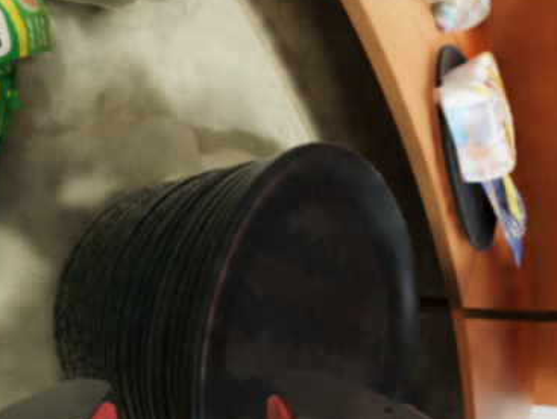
farther from viewpoint point column 17, row 311 vs point column 267, row 275:
point column 17, row 311
viewer distance to point column 334, row 126 (centimetres):
65.0
measured depth of point column 374, row 260 (centimetres):
31.8
point column 398, row 23 distance to camera (centimetres):
38.2
farther one between point column 49, row 237 and point column 495, row 295:
point column 495, row 295
